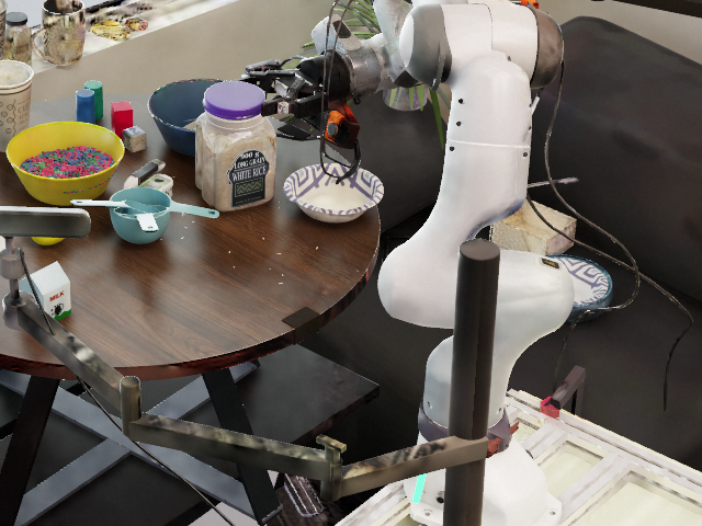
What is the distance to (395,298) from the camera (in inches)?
107.44

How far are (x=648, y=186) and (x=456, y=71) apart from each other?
1.536 meters

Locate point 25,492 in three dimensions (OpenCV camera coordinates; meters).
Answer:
(-0.503, 0.355, 3.249)

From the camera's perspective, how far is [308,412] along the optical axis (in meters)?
3.454

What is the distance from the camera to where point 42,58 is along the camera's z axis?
393.3 centimetres

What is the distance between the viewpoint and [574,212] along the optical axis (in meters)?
2.833

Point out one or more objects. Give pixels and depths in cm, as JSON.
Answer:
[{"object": "yellow bowl", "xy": [38, 140], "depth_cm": 321.4}, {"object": "patterned cup", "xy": [14, 95], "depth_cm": 321.1}, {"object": "purple jar lid", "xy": [229, 95], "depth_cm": 310.5}, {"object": "mug", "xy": [67, 18], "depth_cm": 388.6}, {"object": "large teal measuring cup", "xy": [134, 231], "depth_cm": 302.9}]

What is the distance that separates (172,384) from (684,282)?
1.227 m

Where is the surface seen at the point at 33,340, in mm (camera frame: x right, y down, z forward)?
(-430, 105, 2850)

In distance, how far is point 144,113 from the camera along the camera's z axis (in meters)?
3.395

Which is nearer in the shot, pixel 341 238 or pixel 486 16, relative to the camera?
pixel 486 16

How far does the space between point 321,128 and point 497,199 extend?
479mm

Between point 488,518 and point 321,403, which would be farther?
point 321,403

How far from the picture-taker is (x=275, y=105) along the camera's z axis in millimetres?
3111

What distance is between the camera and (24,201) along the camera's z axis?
315.2cm

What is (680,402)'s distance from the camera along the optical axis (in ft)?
12.917

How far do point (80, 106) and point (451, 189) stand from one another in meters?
0.834

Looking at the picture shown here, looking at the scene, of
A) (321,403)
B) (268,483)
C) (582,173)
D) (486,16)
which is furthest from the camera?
(582,173)
